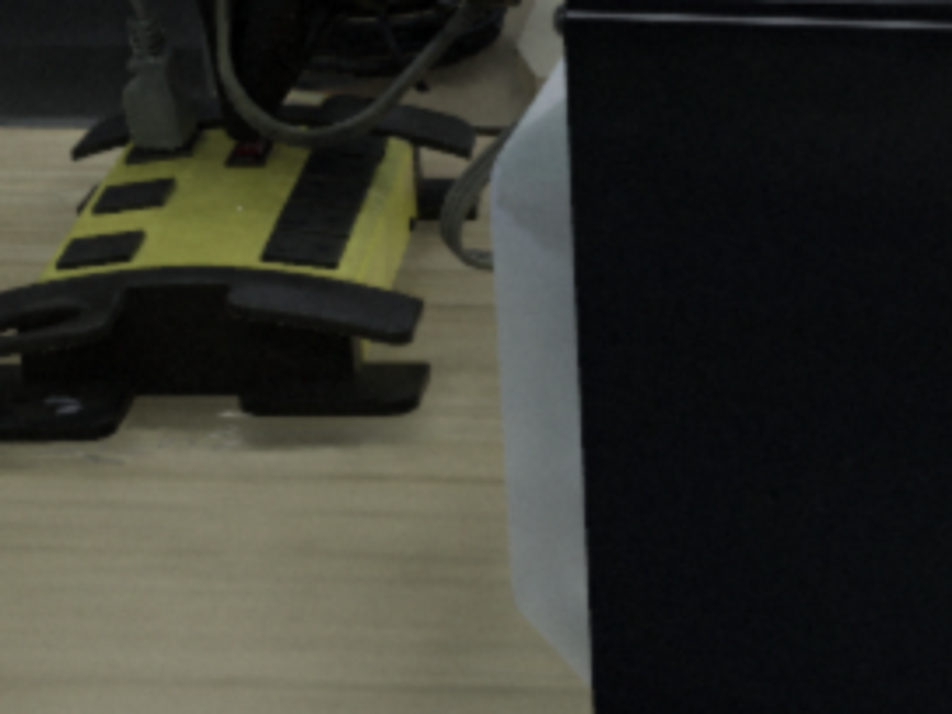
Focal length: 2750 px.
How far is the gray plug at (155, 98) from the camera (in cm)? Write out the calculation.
True size ≈ 5.2 cm
Edges: (134, 14), (167, 146)
Size in the image = sqrt((167 - 134)^2 + (146 - 14)^2) = 136 px
Distance from the camera = focal length * true size / size in the image = 2750 * 5.2 / 136 = 105.1 cm
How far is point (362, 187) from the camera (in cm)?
105.6
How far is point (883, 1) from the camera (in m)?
0.516
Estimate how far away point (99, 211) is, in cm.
103.6
